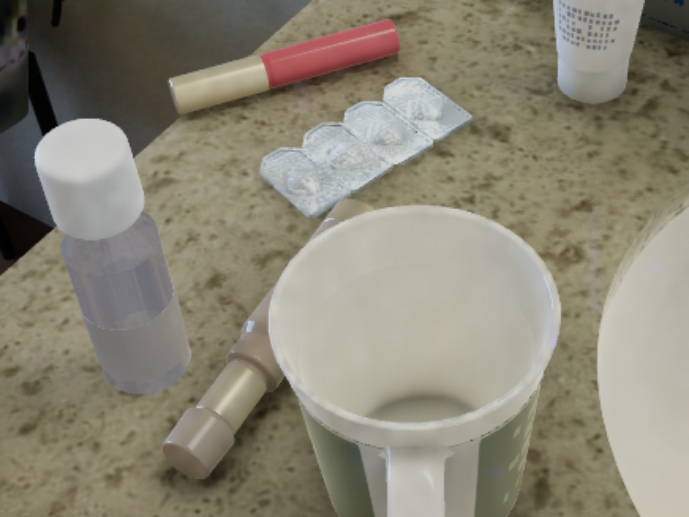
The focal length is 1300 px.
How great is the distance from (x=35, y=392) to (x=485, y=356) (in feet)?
0.613

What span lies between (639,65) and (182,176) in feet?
0.759

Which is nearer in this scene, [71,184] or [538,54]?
[71,184]

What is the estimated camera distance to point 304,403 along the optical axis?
409mm

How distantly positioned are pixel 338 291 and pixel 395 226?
0.030m

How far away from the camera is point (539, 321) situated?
422mm

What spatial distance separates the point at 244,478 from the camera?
496 mm

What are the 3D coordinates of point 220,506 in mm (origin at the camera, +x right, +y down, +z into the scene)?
(-46, 93, 488)

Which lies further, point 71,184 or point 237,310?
point 237,310

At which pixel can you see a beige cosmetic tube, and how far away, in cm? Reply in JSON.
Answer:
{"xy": [252, 353], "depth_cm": 50.4}

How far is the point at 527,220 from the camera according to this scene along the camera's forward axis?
575mm

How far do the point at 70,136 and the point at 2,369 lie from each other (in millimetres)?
132

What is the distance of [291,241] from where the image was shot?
578mm

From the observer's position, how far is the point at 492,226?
43.5 cm

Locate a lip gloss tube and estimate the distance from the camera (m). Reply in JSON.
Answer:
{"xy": [299, 62], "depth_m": 0.638}

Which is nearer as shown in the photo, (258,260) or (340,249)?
(340,249)

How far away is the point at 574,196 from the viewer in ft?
1.911

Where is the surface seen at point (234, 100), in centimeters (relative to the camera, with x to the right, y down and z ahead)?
(-5.4, -7.8, 64.5)

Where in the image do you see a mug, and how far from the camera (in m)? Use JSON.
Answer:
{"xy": [474, 320], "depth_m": 0.465}

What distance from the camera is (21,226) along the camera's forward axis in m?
1.703
